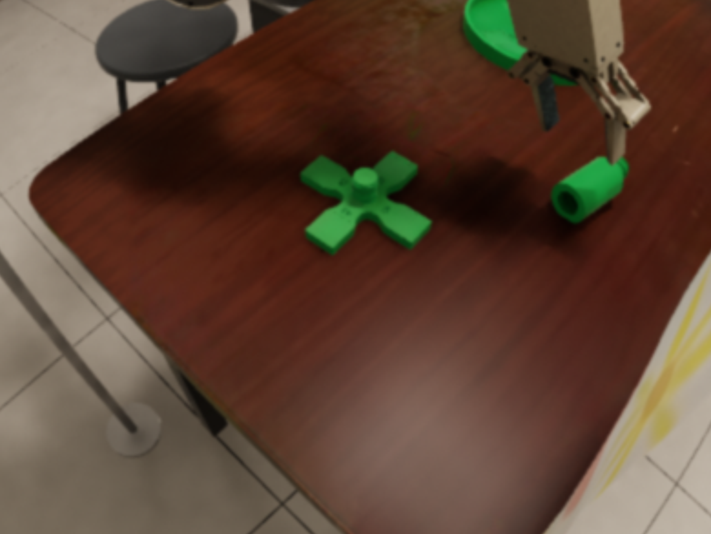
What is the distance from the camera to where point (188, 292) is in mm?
525

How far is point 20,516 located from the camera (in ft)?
3.503

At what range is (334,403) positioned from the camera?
0.471 meters

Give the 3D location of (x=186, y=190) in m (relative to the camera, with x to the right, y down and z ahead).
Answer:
(-0.166, -0.078, 0.592)

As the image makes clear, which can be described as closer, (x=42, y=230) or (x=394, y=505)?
(x=394, y=505)

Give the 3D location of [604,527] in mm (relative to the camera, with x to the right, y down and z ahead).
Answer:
(520, 513, 1107)

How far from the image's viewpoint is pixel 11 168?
1.627 metres

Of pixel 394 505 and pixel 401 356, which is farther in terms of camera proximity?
pixel 401 356

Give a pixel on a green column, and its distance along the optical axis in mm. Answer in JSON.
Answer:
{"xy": [602, 181], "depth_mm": 564}

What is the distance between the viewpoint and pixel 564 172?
0.622 meters

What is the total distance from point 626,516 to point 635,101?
981 mm

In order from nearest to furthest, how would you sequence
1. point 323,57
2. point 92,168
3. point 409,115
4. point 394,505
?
point 394,505, point 92,168, point 409,115, point 323,57

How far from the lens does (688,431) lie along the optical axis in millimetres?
1228

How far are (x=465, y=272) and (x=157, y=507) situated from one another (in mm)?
877

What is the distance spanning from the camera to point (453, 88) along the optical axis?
27.18 inches

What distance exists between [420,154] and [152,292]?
0.301 m

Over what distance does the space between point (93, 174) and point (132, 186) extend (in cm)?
5.3

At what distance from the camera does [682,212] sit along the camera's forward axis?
0.601m
